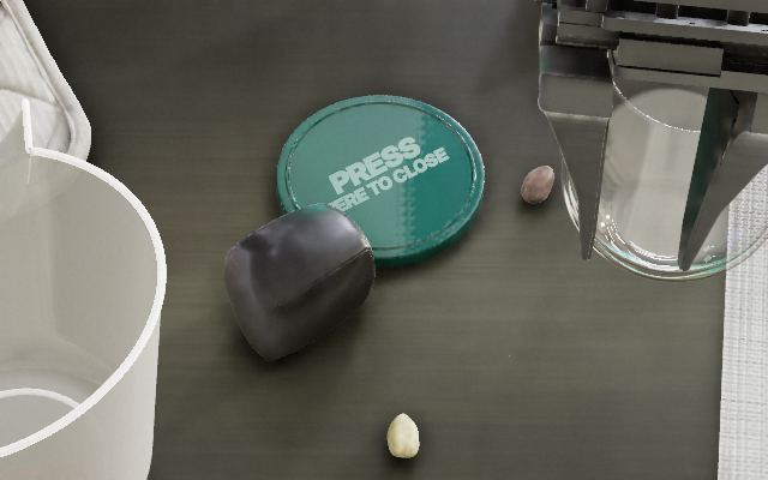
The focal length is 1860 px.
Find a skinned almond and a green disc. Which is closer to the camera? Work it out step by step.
Skinned almond: pixel (406, 441), depth ≈ 71.1 cm
Green disc: pixel (378, 172), depth ≈ 78.9 cm
Depths: 71.1 < 78.9
Closer to the camera: skinned almond
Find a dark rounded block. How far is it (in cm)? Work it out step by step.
Position in the image: (269, 282)
Endpoints: (234, 313), (367, 239)
Apparent size = √((367 − 234)² + (313 − 239)²) = 152 px
Real size ≈ 6.0 cm
Distance from the camera = focal length × real size ÷ apparent size = 1860 × 6.0 ÷ 152 = 73.4 cm
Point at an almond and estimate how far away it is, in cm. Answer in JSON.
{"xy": [531, 186], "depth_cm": 78.4}
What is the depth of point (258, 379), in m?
0.74
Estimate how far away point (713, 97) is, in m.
0.60
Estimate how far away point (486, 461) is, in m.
0.72
